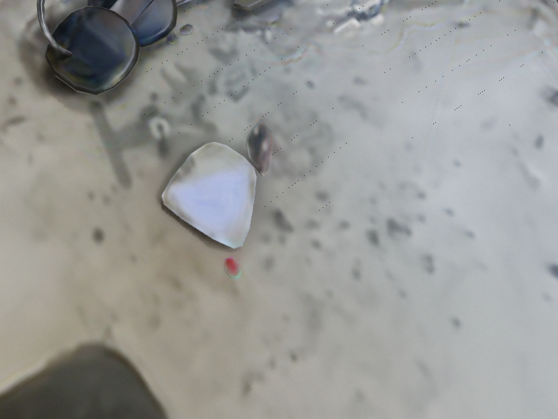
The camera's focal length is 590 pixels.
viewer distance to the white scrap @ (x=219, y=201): 6.1 inches.
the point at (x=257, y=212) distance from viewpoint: 6.2 inches.
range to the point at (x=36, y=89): 6.2 inches.
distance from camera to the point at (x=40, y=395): 5.6 inches.
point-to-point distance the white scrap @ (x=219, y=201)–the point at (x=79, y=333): 1.9 inches.
